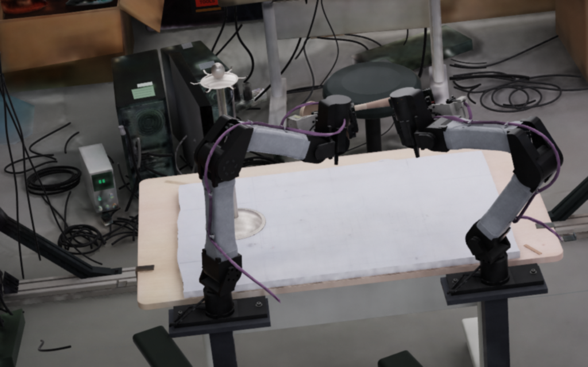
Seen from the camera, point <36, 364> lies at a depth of 4.68 m.
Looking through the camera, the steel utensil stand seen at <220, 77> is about 3.79 m away.
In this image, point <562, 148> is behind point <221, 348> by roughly 1.80 m.
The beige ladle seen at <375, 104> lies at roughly 3.83 m from the camera.
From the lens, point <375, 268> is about 3.76 m away.
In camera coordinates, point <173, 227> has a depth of 4.04 m.
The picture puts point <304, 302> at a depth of 4.16 m.
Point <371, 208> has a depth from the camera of 4.00 m.
